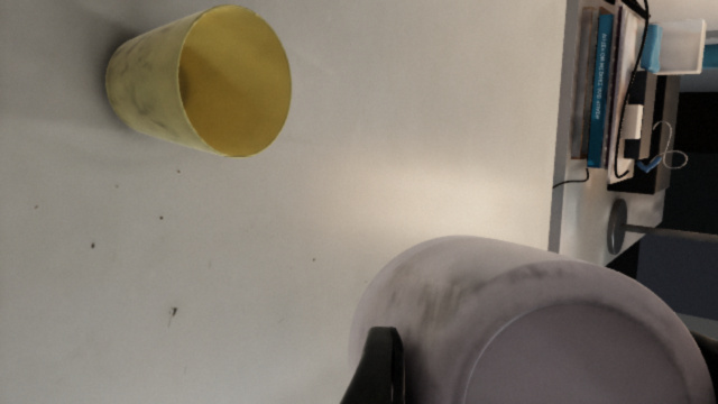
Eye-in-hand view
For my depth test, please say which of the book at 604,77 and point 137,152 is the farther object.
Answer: The book at 604,77
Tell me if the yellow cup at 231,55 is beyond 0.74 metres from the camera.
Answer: No
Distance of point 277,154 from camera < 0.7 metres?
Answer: Yes
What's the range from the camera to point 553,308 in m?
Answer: 0.100 metres
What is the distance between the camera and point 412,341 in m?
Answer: 0.112 metres
